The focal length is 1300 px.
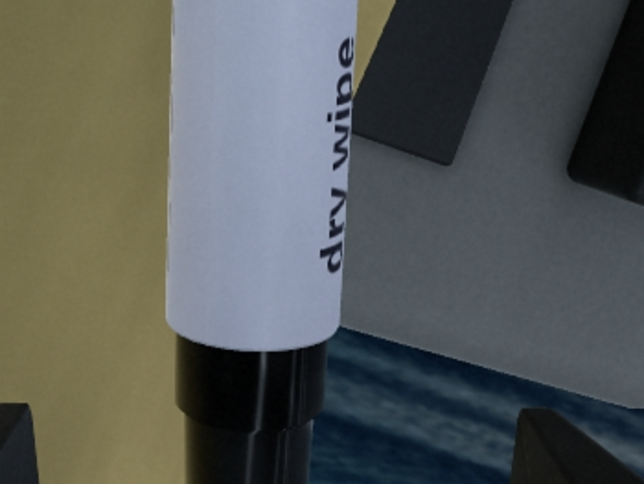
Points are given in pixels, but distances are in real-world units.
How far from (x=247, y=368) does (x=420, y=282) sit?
32.67 inches

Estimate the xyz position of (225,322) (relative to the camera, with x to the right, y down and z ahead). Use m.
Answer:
(-0.009, 0.007, 0.117)

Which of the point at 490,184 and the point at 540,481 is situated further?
the point at 490,184

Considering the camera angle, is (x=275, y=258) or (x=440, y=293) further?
(x=440, y=293)

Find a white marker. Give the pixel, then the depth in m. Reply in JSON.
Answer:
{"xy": [230, 188], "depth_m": 0.114}

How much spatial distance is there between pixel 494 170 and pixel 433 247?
7.1 centimetres

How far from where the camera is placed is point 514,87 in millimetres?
936

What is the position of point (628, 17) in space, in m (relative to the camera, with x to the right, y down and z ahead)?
(0.220, -0.161, 0.948)

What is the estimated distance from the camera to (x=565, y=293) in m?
0.996

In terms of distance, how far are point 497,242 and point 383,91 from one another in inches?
5.98

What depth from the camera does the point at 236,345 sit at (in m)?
0.117

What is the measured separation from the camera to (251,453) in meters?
0.122

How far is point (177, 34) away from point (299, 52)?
12 millimetres

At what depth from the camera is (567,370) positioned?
1019 mm

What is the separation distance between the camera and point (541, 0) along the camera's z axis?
928 mm

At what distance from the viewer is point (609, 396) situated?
105.4cm

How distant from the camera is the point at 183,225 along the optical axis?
0.385 feet
